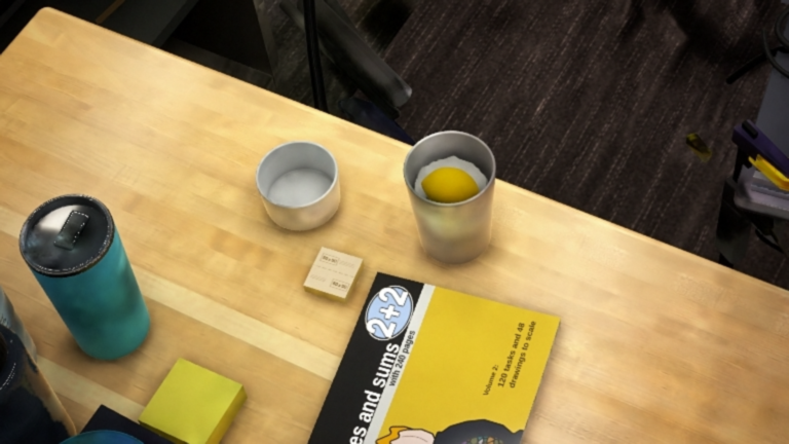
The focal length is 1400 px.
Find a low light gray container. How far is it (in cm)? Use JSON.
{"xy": [298, 198], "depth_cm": 148.5}
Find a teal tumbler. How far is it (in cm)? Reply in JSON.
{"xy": [72, 264], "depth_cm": 126.6}
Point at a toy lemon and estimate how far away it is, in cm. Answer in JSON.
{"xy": [452, 181], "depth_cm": 132.3}
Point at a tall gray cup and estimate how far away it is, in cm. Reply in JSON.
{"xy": [460, 227], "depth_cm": 135.9}
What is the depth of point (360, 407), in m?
1.335
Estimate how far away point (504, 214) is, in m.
1.457
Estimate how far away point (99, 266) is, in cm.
126.5
